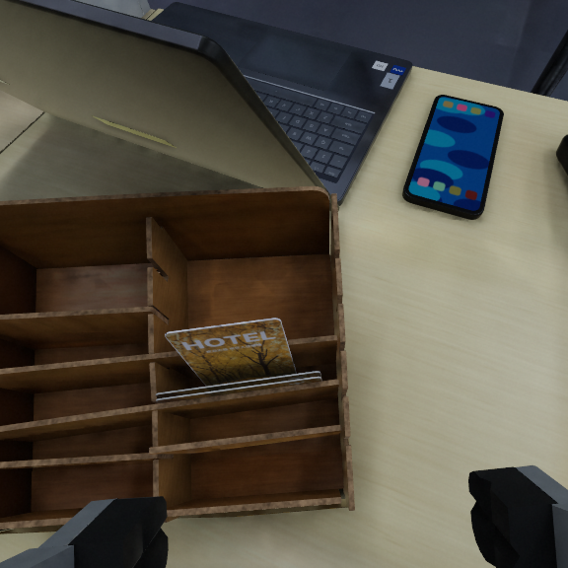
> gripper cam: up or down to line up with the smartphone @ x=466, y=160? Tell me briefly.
Up in the wrist-cam view.
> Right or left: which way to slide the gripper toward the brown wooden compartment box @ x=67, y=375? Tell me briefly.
Left, that's it.
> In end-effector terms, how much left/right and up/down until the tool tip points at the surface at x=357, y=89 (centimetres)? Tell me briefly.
4.6 centimetres right and 30.0 centimetres up.
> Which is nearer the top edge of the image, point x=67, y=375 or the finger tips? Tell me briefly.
Point x=67, y=375 is nearer the top of the image than the finger tips.
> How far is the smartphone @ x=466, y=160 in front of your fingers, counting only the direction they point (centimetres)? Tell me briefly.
26.9 centimetres in the pointing direction.
